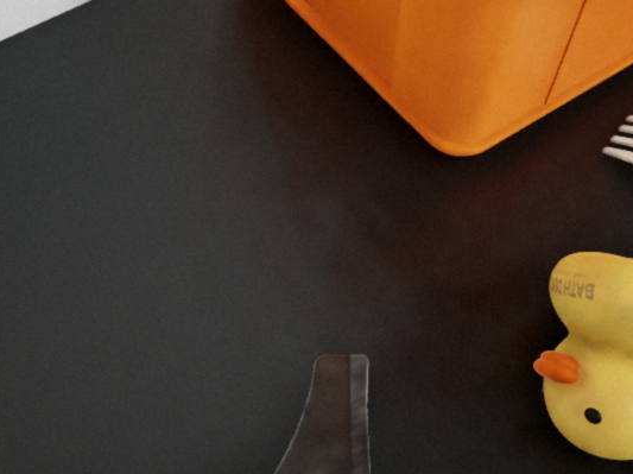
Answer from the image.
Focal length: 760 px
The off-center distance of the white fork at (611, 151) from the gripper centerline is 4.3 cm to the right.
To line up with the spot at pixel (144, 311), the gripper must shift left.
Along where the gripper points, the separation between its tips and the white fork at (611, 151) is 11.0 cm.
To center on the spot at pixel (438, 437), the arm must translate left.
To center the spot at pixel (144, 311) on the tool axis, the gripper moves 8.3 cm to the left and 2.4 cm down.
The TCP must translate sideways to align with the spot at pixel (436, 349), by 1.1 cm to the left.
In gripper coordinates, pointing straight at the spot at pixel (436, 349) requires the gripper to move down.
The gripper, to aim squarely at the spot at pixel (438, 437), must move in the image down.
